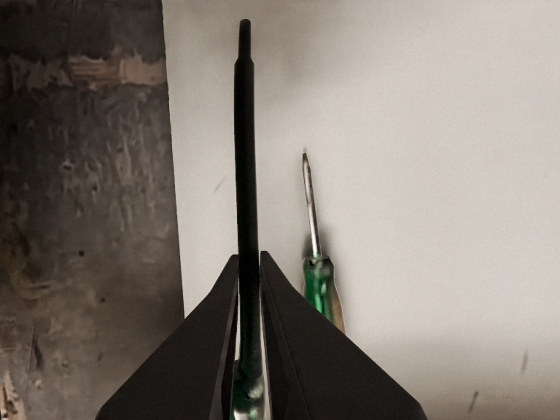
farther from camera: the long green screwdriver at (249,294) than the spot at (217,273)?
no
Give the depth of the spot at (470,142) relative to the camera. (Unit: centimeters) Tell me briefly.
19.5 centimetres or so.
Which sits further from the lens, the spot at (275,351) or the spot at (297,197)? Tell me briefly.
The spot at (297,197), I'd say.
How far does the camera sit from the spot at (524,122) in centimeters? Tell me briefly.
Approximately 20.0 centimetres.
